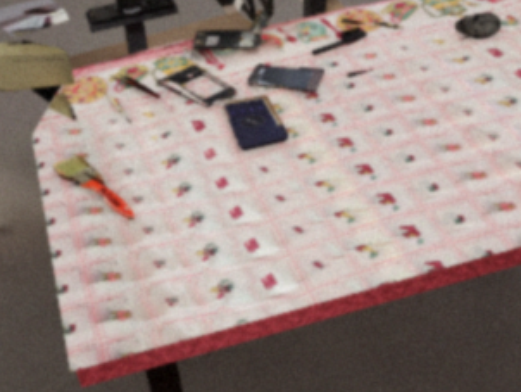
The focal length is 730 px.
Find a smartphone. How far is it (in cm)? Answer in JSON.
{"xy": [261, 126], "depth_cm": 135.5}
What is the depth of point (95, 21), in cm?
169.7
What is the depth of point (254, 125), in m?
1.362
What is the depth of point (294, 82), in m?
1.455
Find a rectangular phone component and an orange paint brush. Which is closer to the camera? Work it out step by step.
Rectangular phone component: pixel (316, 75), depth ≈ 147.0 cm
Orange paint brush: pixel (68, 168), depth ≈ 133.4 cm
Comparison: 133.4 < 147.0
Closer to the camera: orange paint brush
